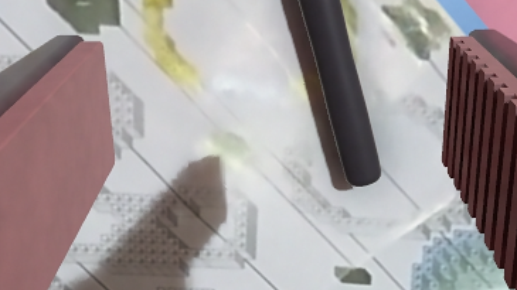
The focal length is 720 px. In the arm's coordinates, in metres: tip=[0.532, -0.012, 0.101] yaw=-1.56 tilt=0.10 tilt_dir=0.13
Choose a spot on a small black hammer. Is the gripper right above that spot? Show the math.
Small black hammer: at (320, 3)
Where the gripper would land: (282, 25)
Offset right in the image ~ 0.010 m
Offset up in the image ~ 0.006 m
Image right, in the arm's axes = (cos(yaw), sin(yaw)) = (cos(-1.56), sin(-1.56)) = (0.011, -1.000)
Image up, in the arm's axes = (-sin(yaw), cos(yaw)) = (1.000, 0.011)
Move = offset right * image right + offset up * image up = 0.010 * (0.011, -1.000) + 0.006 * (1.000, 0.011) = (0.006, -0.010) m
Goal = tip + move = (0.532, -0.012) + (0.006, -0.010) = (0.538, -0.022) m
Length of the move = sqrt(0.006**2 + (-0.010)**2) = 0.012 m
Lined up (within 0.02 m)? 0.012 < 0.02, so yes
